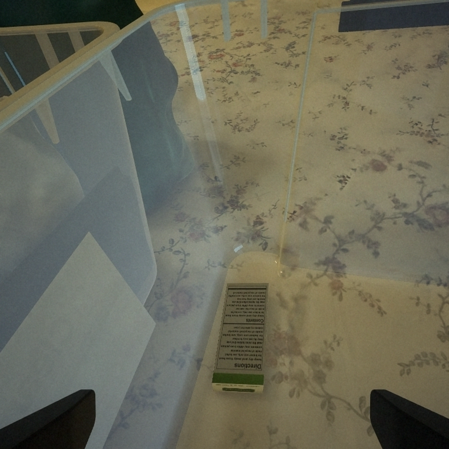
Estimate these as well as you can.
What's the actual width across the small carton (millimetres)?
=> 45 millimeters
length the small carton please
Use millimetres.
=> 104 millimeters
Could you estimate how far the small carton is from the camera (millimetres)?
=> 277 millimeters
